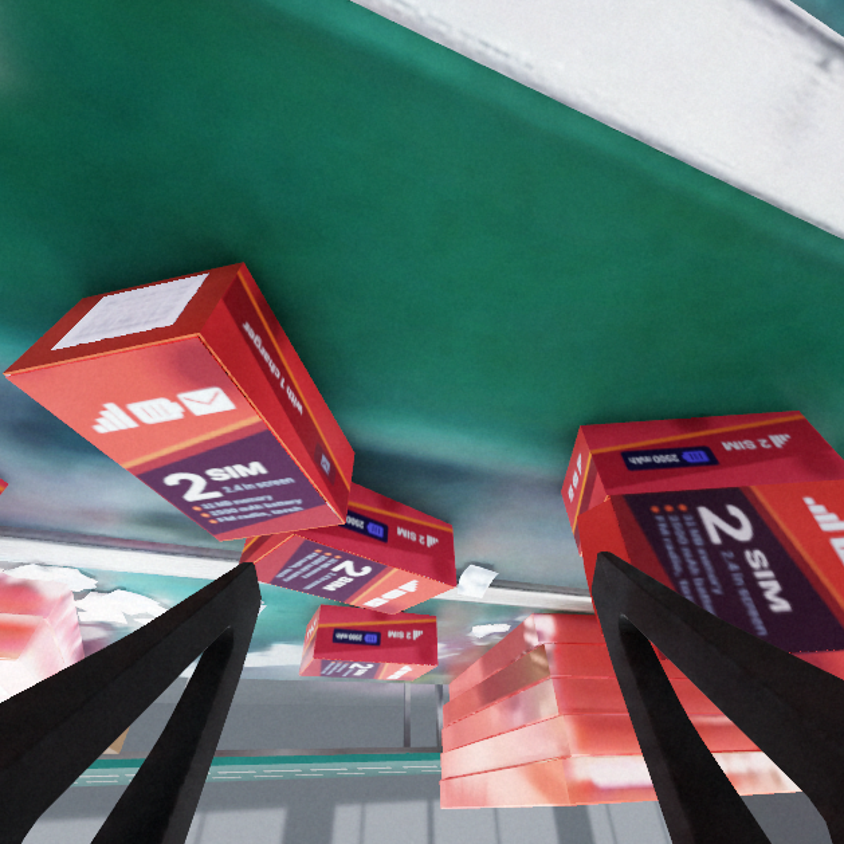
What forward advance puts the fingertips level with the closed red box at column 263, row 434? roughly 3.2 inches
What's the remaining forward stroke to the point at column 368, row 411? roughly 5.8 inches
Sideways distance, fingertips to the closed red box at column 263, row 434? 2.8 inches left
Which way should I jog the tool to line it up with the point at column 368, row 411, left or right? left
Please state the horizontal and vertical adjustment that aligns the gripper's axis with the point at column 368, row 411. 1.4 inches left; 0.6 inches down
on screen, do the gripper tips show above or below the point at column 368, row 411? below
